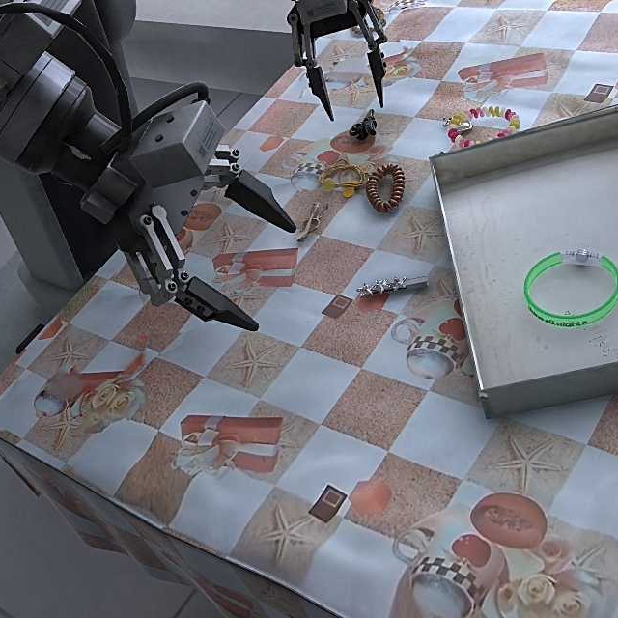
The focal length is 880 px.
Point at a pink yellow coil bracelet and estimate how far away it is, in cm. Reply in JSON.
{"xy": [514, 124], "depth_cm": 90.1}
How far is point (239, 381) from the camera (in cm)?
79.2
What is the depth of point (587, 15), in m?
0.98
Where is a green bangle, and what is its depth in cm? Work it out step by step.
Pixel: (597, 314)
Edge pixels: (531, 311), (615, 265)
Size in pixels = sqrt((615 - 531)^2 + (311 - 265)^2) = 96 px
Physical size ≈ 8.0 cm
Depth = focal length * physical size / size in pixels = 880 * 8.0 / 96 = 73.3 cm
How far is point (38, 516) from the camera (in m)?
1.45
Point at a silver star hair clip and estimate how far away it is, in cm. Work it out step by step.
Pixel: (421, 281)
Edge pixels: (357, 290), (427, 278)
Size in pixels = sqrt((427 - 357)^2 + (290 - 278)^2) = 71 px
Physical size ≈ 6.6 cm
Depth = focal length * physical size / size in pixels = 880 * 6.6 / 71 = 81.8 cm
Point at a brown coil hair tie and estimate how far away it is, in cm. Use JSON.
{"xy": [396, 191], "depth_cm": 88.2}
